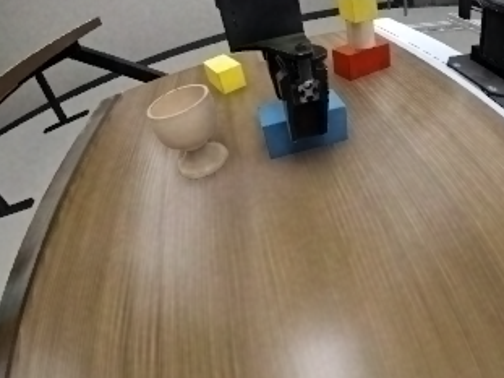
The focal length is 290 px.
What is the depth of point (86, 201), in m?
0.232
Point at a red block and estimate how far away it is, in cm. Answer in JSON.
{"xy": [358, 65], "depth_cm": 27.6}
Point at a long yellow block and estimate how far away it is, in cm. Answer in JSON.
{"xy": [232, 80], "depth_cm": 31.6}
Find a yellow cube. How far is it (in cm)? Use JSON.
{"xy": [350, 7], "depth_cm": 24.1}
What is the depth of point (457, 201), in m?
0.147
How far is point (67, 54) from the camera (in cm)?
36.1
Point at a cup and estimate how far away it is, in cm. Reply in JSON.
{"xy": [187, 122], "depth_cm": 18.5}
